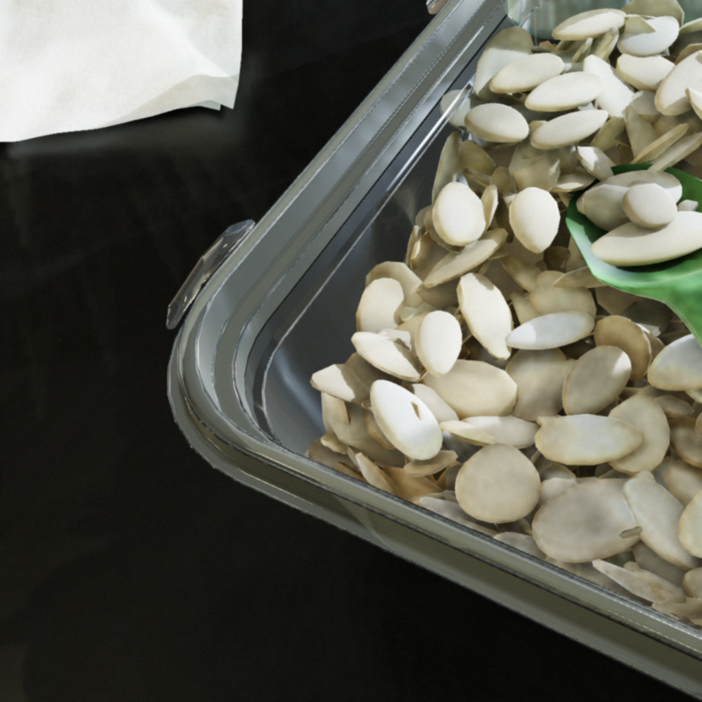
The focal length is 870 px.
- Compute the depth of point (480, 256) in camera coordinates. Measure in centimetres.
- 18.9 centimetres
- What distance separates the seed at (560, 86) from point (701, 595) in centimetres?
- 12.1 centimetres
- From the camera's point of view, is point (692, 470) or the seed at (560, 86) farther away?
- The seed at (560, 86)
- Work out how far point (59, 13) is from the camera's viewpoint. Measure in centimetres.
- 37.1 centimetres
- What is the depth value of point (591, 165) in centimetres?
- 19.4 centimetres
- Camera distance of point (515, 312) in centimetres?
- 19.6 centimetres
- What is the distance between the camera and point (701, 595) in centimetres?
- 13.6 centimetres
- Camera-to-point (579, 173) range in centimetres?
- 19.9 centimetres
